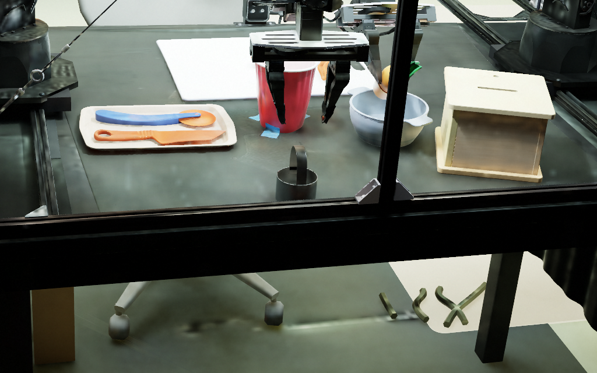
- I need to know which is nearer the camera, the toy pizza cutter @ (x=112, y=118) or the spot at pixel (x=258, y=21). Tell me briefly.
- The toy pizza cutter @ (x=112, y=118) is closer.
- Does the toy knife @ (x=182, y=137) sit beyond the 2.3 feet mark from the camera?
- Yes
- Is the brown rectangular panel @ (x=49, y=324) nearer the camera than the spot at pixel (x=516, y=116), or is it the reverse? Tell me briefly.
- It's the spot at pixel (x=516, y=116).
